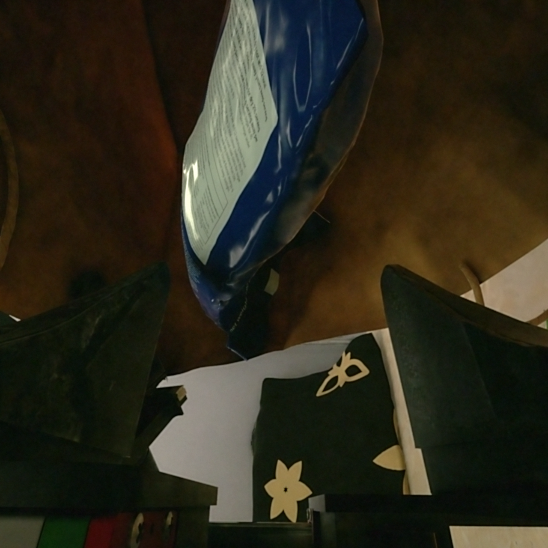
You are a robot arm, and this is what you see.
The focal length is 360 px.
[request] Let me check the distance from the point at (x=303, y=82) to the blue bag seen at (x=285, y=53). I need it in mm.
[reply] 13 mm
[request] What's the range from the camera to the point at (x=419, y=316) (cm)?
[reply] 11.2 cm
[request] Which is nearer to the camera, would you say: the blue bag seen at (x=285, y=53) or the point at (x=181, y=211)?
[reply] The blue bag seen at (x=285, y=53)
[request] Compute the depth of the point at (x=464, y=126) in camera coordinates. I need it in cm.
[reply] 17.5 cm
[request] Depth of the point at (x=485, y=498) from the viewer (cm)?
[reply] 6.9 cm
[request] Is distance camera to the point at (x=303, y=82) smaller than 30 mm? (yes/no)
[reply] No
